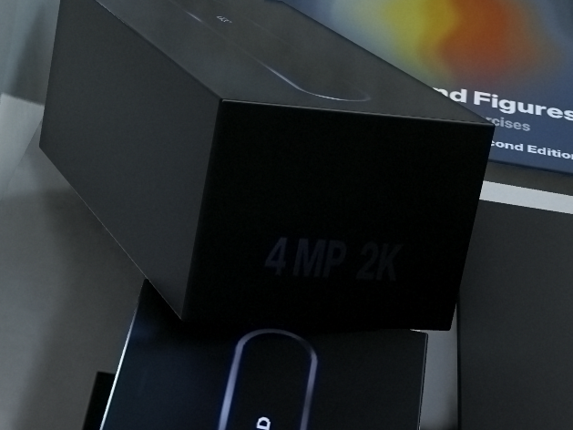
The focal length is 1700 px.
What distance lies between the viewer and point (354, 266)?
0.57 m

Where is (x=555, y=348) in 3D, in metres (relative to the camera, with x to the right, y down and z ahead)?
(0.094, 0.046, 0.592)

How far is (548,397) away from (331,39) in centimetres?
18.2

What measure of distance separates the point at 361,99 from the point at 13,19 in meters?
0.17

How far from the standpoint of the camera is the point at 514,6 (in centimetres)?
96.4

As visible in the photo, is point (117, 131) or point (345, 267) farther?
point (117, 131)

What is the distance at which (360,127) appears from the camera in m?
0.56

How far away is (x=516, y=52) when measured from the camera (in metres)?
0.93

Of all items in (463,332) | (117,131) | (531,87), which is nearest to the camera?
(463,332)

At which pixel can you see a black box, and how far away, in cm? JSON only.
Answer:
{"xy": [166, 95], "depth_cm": 58.3}

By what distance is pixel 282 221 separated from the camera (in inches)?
21.94

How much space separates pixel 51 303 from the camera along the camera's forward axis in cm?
68.3

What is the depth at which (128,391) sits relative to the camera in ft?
1.79

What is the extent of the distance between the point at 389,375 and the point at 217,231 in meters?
0.08

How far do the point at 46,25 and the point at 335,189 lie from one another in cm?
22.9

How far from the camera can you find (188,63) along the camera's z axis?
57.9cm

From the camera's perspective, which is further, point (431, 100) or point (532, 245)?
point (532, 245)

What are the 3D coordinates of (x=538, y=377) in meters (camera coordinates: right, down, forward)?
(0.086, 0.055, 0.579)
